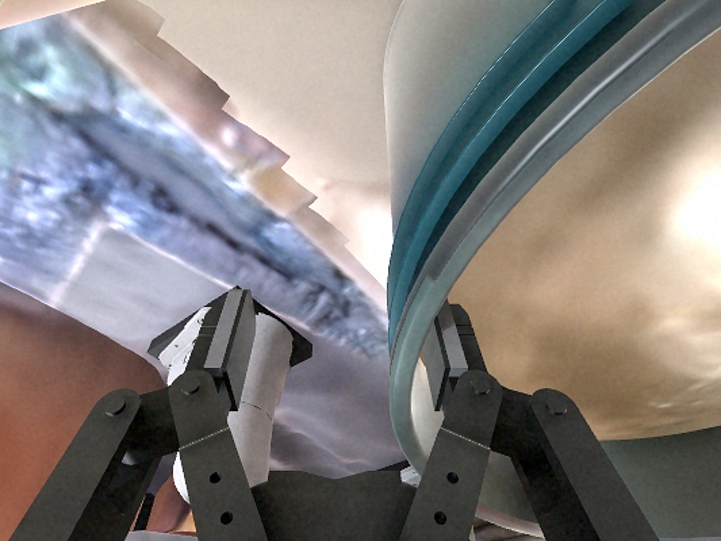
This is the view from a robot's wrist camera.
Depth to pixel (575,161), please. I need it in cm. 15.1 cm.
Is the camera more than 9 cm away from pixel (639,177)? Yes.
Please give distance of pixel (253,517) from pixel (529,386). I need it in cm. 18.5 cm.
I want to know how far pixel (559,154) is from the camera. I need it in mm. 88 mm.
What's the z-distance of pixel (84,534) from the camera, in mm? 89 mm.
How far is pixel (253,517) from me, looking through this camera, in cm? 8.4 cm.
